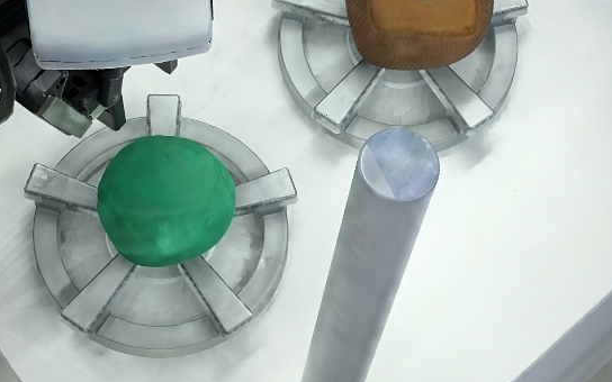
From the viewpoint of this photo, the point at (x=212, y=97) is 92.8 cm away.
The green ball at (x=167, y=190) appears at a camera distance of 82.0 cm.
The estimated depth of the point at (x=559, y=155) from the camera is 92.5 cm.
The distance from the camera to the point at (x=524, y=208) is 91.1 cm.
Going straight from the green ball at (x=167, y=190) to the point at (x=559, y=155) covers 22.9 cm.
